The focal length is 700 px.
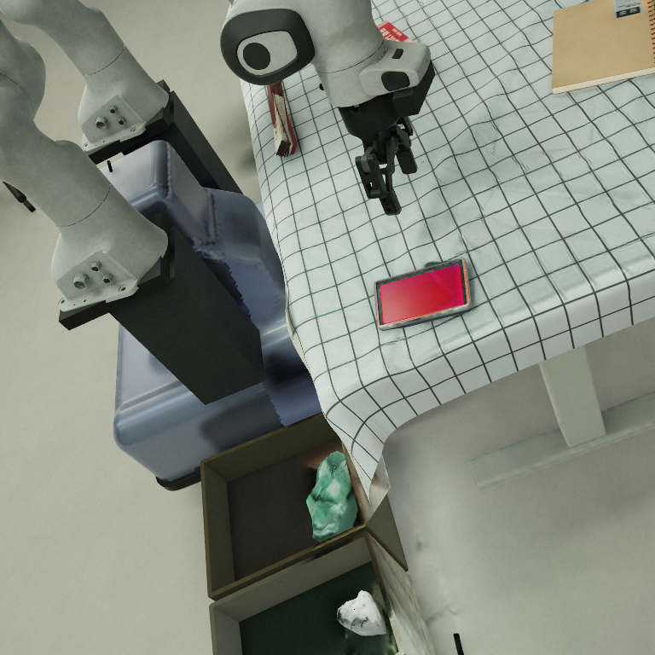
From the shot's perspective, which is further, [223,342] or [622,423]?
[622,423]

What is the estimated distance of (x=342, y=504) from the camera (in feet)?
4.484

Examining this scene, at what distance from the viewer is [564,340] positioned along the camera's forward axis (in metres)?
0.879

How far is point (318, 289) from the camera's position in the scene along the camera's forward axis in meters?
1.004

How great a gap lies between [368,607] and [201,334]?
57.4 cm

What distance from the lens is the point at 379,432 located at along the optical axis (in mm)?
915

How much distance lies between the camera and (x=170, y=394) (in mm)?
1496

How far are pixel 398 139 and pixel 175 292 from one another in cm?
48.4

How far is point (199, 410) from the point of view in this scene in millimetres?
1486

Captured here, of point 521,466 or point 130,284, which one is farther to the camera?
point 521,466

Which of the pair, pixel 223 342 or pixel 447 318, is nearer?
pixel 447 318

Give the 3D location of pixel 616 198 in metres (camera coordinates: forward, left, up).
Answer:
(0.885, -0.367, 0.164)

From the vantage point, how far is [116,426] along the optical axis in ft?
4.984

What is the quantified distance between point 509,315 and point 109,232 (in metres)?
0.642

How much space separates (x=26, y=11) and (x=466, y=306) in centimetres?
97.8

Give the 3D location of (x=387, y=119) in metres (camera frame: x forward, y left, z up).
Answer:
(0.853, -0.074, 0.255)

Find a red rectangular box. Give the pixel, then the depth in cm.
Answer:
[438,291], 89.6 cm

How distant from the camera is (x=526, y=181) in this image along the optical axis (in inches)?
38.18

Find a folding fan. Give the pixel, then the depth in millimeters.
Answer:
(278, 113), 1291 millimeters
